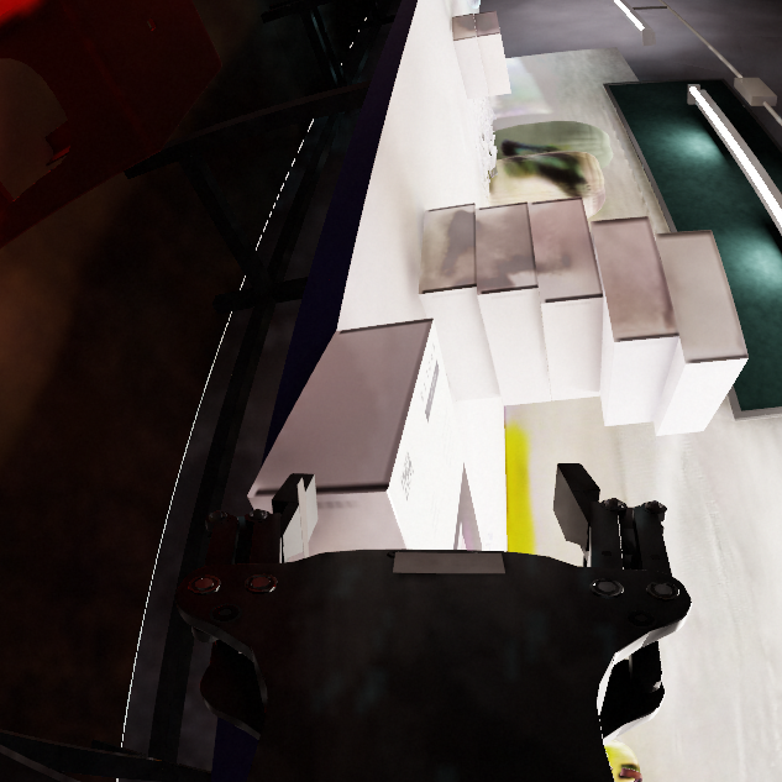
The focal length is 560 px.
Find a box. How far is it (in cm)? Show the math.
Position in the image: (584, 303)
Endpoints: (540, 302), (602, 294)
Size in pixels = √((602 − 540)² + (302 − 294)²) = 63 px
True size ≈ 4.9 cm
Depth = focal length × true size ÷ size in pixels = 560 × 4.9 ÷ 63 = 43.6 cm
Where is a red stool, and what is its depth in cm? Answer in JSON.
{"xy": [125, 108], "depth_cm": 52.9}
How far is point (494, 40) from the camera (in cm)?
100.3
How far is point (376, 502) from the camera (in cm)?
17.1
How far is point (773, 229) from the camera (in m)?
1.280
